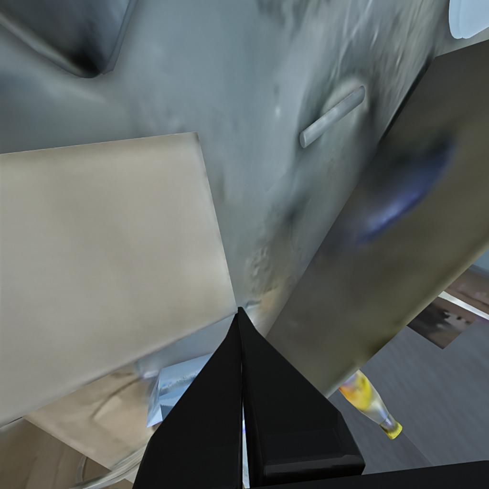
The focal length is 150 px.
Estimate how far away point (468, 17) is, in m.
0.120
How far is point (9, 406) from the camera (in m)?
0.062
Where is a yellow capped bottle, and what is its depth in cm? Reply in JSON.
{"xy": [374, 406], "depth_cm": 29.8}
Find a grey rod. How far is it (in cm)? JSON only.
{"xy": [325, 122], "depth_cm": 11.0}
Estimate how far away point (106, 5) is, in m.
0.044
